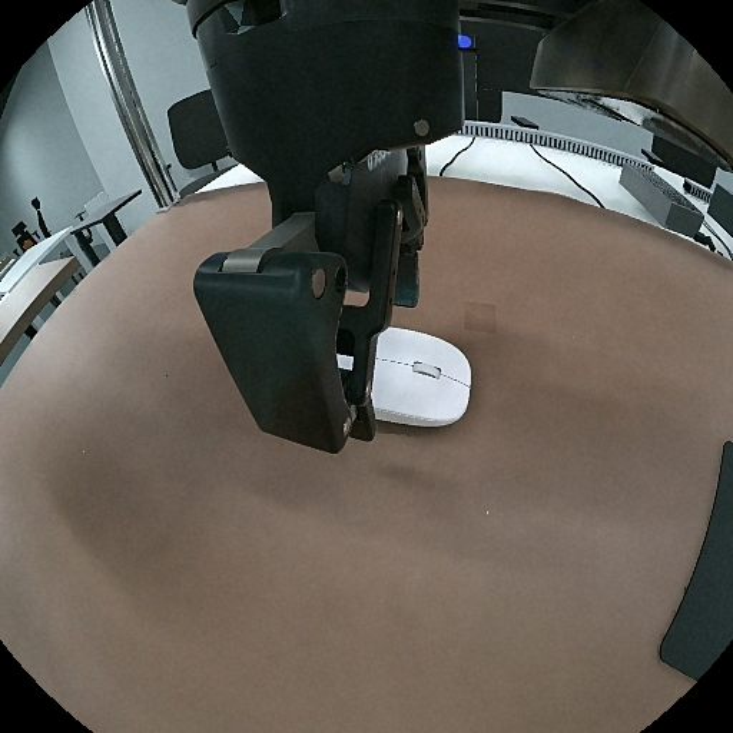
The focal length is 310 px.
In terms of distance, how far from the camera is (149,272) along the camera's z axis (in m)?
0.354

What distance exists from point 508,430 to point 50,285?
103.6 centimetres

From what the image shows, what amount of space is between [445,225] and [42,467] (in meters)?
0.493

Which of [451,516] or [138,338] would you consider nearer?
[451,516]

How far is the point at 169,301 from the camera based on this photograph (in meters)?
0.294

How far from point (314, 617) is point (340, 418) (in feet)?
0.373

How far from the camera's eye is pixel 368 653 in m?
0.103

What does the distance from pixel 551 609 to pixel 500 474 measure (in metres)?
0.079

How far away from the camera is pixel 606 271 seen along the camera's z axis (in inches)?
9.37

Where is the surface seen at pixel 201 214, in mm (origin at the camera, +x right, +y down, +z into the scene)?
(-291, -269, 457)

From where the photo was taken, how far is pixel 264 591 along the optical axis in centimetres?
12.6

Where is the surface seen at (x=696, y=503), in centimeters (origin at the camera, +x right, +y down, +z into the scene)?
(20.8, 8.6, 10.5)

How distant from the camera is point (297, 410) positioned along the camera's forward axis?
0.075 meters

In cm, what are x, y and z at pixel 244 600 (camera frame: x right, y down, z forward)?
(-6.3, 12.1, 12.3)

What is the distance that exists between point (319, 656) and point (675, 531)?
20.7 cm

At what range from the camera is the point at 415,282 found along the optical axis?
17.8cm

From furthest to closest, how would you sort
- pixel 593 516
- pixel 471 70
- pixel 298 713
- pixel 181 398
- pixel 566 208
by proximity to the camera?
pixel 471 70, pixel 566 208, pixel 181 398, pixel 593 516, pixel 298 713

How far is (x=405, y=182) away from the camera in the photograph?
100 millimetres

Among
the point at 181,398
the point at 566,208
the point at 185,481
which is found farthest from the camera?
the point at 566,208

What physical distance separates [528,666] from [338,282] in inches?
7.10

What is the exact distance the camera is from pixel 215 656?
0.332 feet

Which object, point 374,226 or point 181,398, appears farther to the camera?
point 181,398

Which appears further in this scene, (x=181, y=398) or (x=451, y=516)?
(x=181, y=398)
